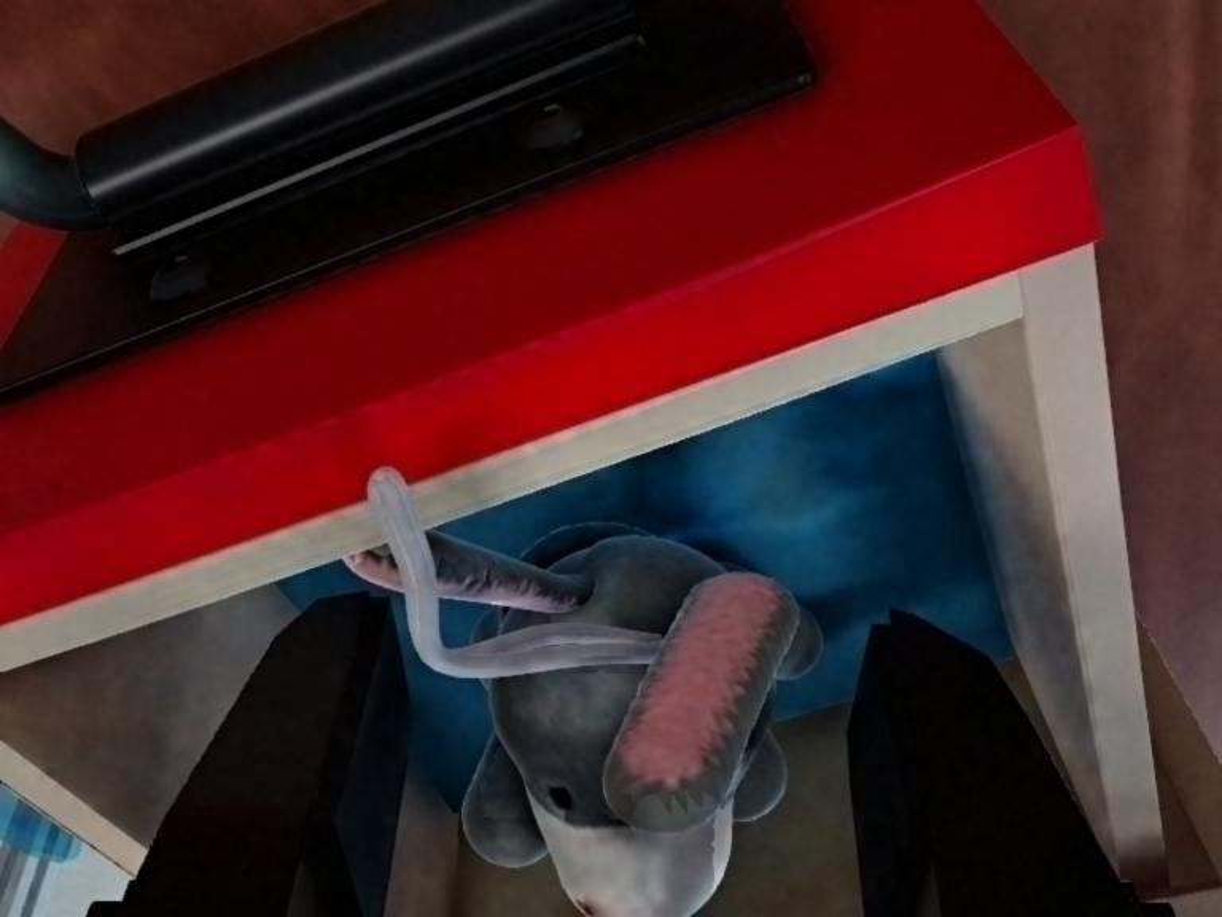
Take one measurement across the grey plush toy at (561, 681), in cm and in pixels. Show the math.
Real span ≈ 4.3 cm
Edge pixels: (512, 867), (603, 522)
Apparent span = √((603 - 512)² + (867 - 522)²) = 357 px
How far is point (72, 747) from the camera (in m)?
0.120
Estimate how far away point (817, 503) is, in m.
0.161
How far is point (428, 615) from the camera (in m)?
0.090
